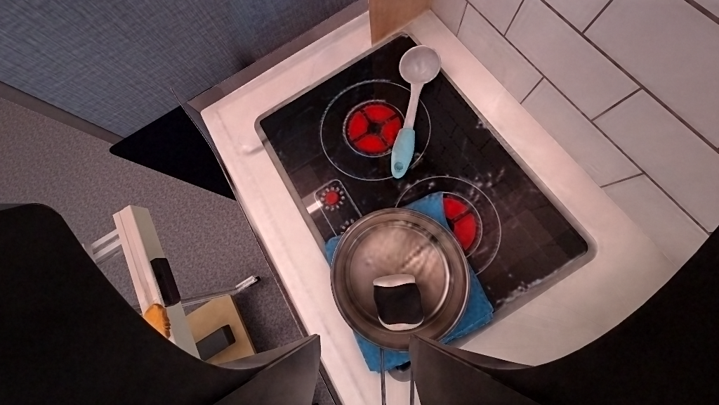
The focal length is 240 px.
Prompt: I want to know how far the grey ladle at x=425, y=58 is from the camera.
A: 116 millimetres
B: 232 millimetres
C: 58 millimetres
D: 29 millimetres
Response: B

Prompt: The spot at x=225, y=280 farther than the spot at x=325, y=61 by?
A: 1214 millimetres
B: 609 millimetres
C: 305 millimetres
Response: B

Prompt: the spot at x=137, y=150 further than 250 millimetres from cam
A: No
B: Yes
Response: B

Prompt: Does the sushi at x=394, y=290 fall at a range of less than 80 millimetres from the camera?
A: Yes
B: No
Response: B

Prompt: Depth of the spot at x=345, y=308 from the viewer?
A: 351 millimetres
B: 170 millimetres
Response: B

